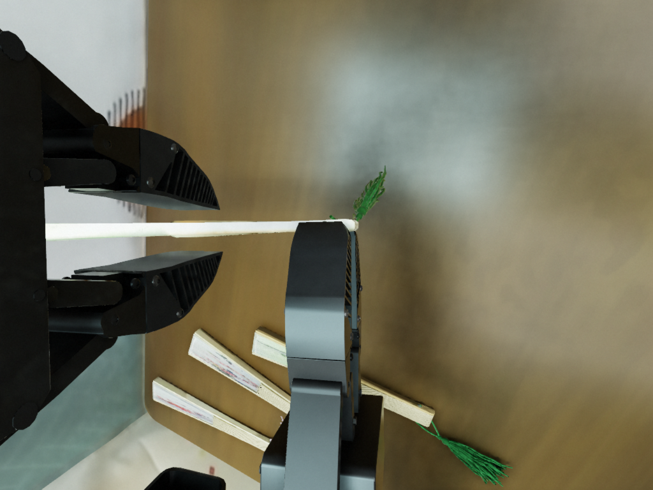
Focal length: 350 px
Input: Tell me if pixel column 21, row 342 is beyond 5 centimetres from the camera.
Output: Yes.
Input: Let me check the distance from the white folding fan at column 201, row 340 to the green folding fan at column 226, row 228. A rough figure will do. Say it as you would aloud.
Output: Thirty centimetres.
Input: in the picture how much farther away the white folding fan at column 201, row 340 is than the green folding fan at column 226, row 228
A rough figure will do. Say it as you would aloud.
Output: Twenty-five centimetres.
Input: How far back from the lens is pixel column 502, row 458? A rough figure will do. Say it as you would aloud.
Output: Thirty-five centimetres.
Input: At what distance from the camera does pixel column 1, row 453 appear? A rough figure will do. Say it as you would aloud.
Output: Thirty-six centimetres.
